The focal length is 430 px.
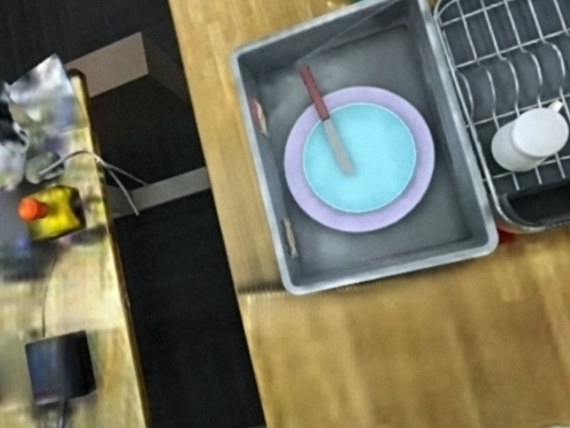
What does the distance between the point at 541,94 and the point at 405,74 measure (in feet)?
0.660

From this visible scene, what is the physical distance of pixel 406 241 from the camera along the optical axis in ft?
2.344

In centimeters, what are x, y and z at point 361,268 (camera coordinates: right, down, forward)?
(11.5, 8.3, 66.0)

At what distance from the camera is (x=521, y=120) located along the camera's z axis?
0.570 metres

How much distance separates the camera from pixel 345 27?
2.250 feet

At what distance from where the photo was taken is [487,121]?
66.2 cm

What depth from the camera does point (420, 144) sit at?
71.1 centimetres

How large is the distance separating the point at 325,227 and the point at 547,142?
0.335 metres

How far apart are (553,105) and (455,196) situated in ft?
0.589

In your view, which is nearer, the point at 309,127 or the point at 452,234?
the point at 452,234

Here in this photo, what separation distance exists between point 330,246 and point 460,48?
373 millimetres

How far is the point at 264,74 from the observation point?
2.563ft

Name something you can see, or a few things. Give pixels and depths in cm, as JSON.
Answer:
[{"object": "light blue plate", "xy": [368, 128], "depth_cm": 73.4}, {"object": "white cup", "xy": [538, 127], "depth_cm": 56.6}, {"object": "table knife", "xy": [313, 89], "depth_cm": 72.6}]

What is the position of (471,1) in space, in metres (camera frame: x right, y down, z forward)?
(0.293, -0.333, 0.701)

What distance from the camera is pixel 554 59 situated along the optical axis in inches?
26.25

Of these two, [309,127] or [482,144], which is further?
[309,127]

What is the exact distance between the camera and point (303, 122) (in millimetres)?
744
